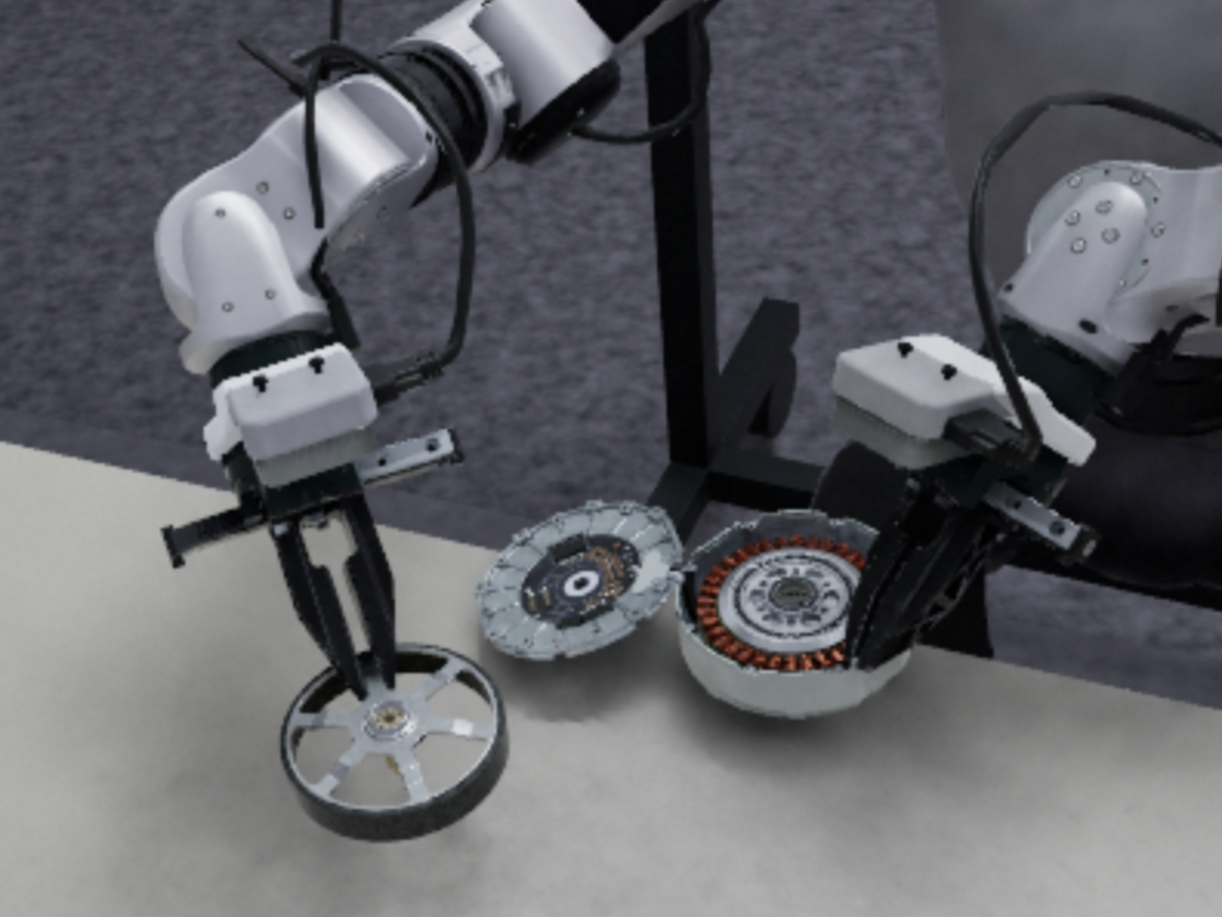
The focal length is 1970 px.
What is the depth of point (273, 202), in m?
0.76
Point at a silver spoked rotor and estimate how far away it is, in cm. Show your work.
Pixel: (402, 711)
Edges: (287, 778), (502, 707)
Size in pixels = sqrt((502 - 287)**2 + (778 - 707)**2) = 226 px
True size ~ 8.4 cm
Distance = focal length * true size / size in pixels = 1970 * 8.4 / 226 = 73.2 cm
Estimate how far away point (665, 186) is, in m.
1.69
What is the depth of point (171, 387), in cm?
234.4
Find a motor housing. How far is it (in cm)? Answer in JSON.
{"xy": [816, 569], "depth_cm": 80.9}
